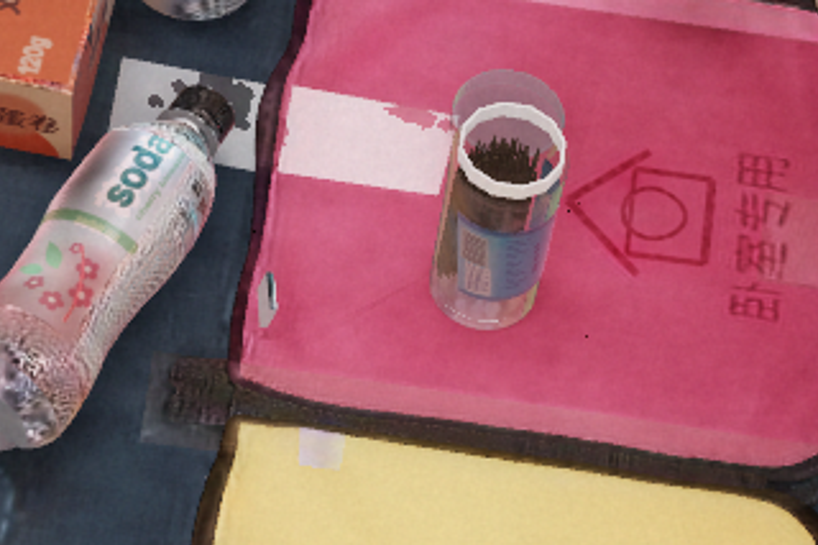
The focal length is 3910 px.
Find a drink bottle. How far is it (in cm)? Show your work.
Position in the image: (57, 351)
Opposite edges: (32, 240), (135, 312)
Size in the image = √((135 − 32)² + (312 − 240)²) = 126 px
True size ≈ 5.6 cm
Depth = focal length × true size ÷ size in the image = 3910 × 5.6 ÷ 126 = 173.8 cm
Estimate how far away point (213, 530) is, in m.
1.741
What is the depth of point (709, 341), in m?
1.843
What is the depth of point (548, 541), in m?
1.769
